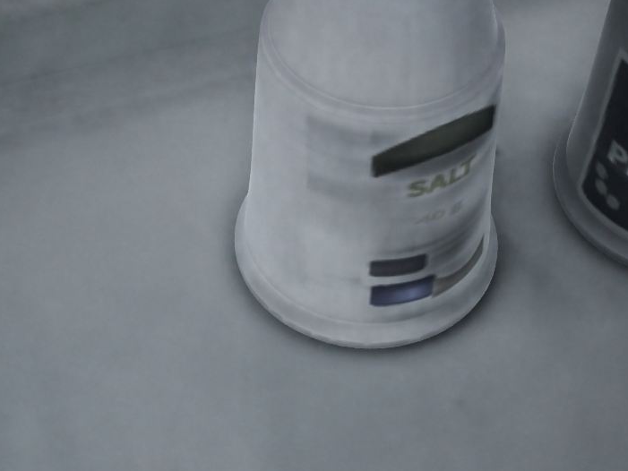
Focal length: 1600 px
Question: Checking: how far is the white salt shaker at (x=412, y=199) from pixel (x=129, y=398), in cm? Tell me briefly.
Answer: The distance is about 5.9 centimeters.

Question: Distance between pixel (x=55, y=284) and pixel (x=157, y=383) please
Give it in cm. Tell me briefly.
Answer: 2.8 centimeters or so.

Question: Tell me the distance from the viewpoint to the white salt shaker at (x=412, y=199). Give it in cm. Tell me briefly.
Answer: 24.7 centimeters.

Question: how far away is pixel (x=61, y=18) from the camera in this shot
Give it in cm. Tell me briefly.
Answer: Around 29.4 centimeters.

Question: How far is pixel (x=61, y=18) from pixel (x=243, y=408), in cm? Tell me briefly.
Answer: Approximately 8.3 centimeters.

Question: If I'm looking through this camera, how far away is pixel (x=55, y=284), in cm? Tell me briefly.
Answer: That's 27.8 centimeters.

Question: Give the depth of pixel (x=129, y=398) relative to the camera. Give it in cm. Tell me briefly.
Answer: Pixel (x=129, y=398) sits about 26.4 centimeters away.

Question: What is the depth value of pixel (x=243, y=408), in cm? Tell me briefly.
Answer: I'd estimate 26.3 centimeters.

